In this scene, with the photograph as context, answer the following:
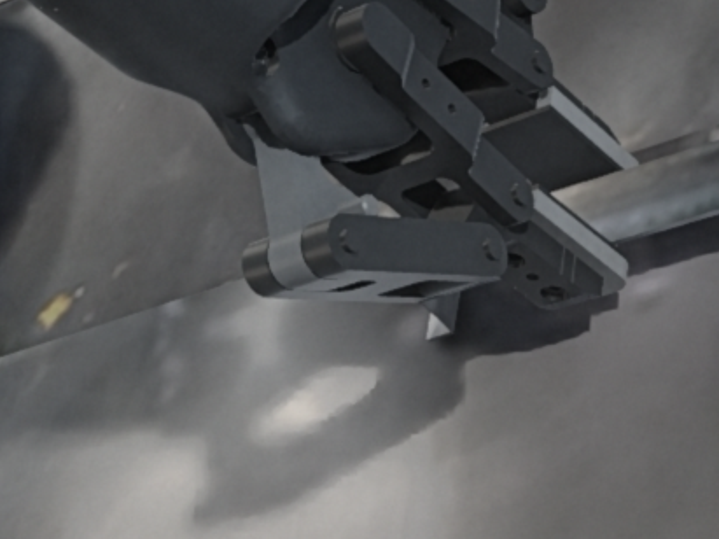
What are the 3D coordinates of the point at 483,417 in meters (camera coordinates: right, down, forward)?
(0.030, 0.036, 0.616)

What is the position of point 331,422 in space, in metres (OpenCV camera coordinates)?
(-0.007, 0.039, 0.653)

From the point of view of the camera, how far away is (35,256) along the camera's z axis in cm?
79.6

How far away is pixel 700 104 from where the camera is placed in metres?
0.63

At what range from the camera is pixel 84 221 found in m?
0.79

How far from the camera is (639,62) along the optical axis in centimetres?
65.0

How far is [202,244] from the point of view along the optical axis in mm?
739

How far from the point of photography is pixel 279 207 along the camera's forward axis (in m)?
0.52

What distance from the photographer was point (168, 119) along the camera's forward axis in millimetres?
785

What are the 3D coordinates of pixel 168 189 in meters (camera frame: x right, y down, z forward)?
(-0.057, -0.024, 0.765)

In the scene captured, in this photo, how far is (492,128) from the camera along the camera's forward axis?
0.59m

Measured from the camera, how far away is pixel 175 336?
0.72m
